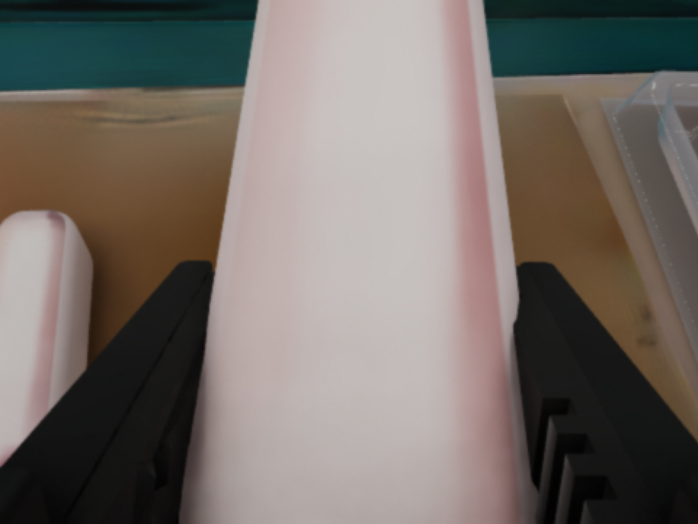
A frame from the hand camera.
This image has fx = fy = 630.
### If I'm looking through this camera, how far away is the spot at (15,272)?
About 23.3 centimetres

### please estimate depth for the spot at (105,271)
About 27.8 centimetres

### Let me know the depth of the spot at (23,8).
About 38.2 centimetres

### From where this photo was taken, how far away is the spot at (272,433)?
About 4.7 centimetres

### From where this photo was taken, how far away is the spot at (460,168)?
About 6.1 centimetres

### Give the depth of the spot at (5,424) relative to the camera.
About 20.6 centimetres

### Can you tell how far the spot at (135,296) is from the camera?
About 27.4 centimetres

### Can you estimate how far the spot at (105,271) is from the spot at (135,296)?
About 1.9 centimetres

